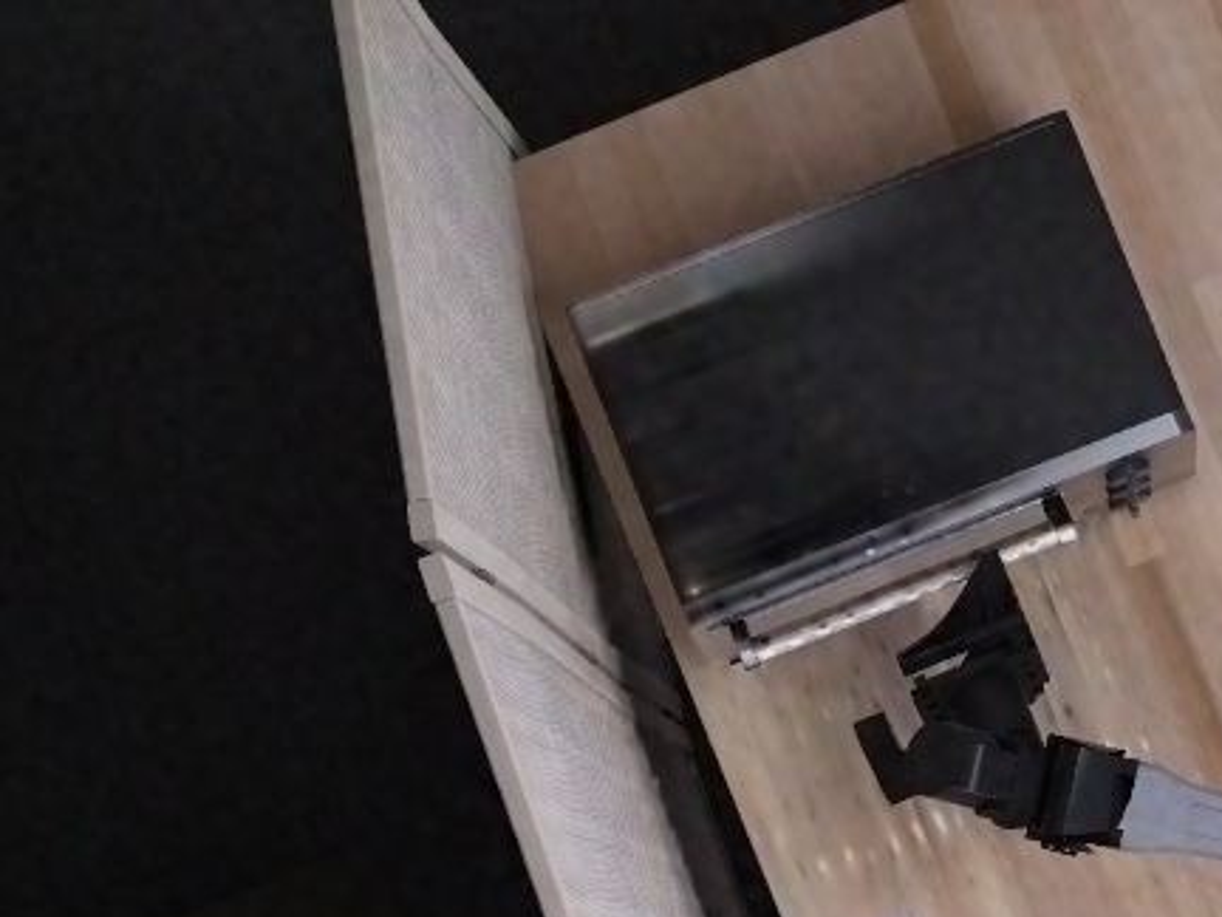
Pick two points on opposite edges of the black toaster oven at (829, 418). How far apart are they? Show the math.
Actual size ≈ 41.2 cm
Endpoints: (636, 495), (1139, 297)
Size in the image = √((1139 - 636)² + (495 - 297)²) = 541 px
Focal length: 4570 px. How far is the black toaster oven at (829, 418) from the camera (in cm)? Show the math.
Distance from the camera = focal length · actual size / size in the image = 4570 · 41.2 / 541 = 348.0 cm
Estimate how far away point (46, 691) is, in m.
4.498
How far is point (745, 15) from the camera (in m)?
4.518
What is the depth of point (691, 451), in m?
3.482
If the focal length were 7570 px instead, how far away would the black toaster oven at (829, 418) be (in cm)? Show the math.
Distance from the camera = focal length · actual size / size in the image = 7570 · 41.2 / 541 = 576.5 cm
